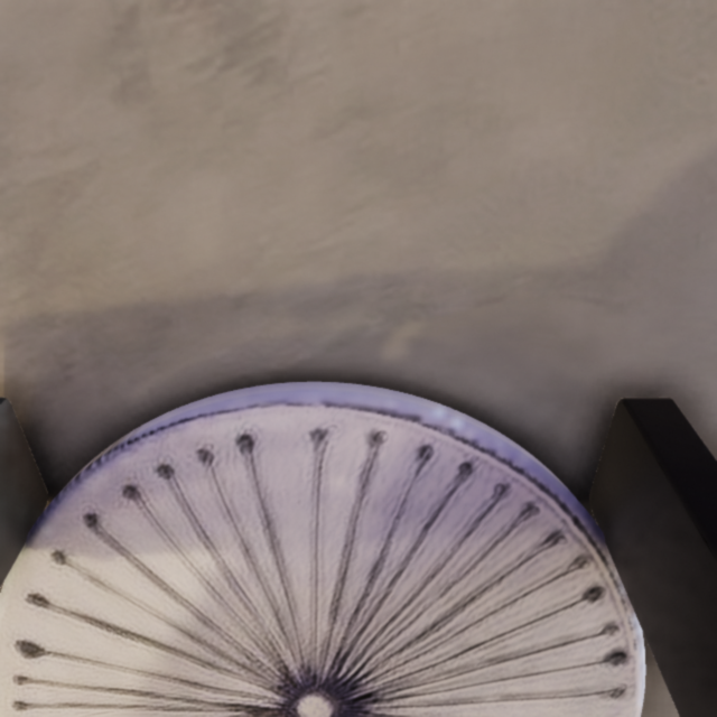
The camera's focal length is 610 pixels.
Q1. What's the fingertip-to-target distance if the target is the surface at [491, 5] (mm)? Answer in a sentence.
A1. Measured from the fingertips, the surface at [491, 5] is 61 mm away.

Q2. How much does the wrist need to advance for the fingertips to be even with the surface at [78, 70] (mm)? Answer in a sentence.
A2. Projected onto the approach axis, the distance from the fingertips to the surface at [78, 70] comes to 6 mm.

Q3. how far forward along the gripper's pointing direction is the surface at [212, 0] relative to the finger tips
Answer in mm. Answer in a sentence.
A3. In the gripper's forward direction, the gap from the tips to the surface at [212, 0] measures 9 mm.

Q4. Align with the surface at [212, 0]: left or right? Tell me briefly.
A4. The surface at [212, 0] lies to the gripper's left.

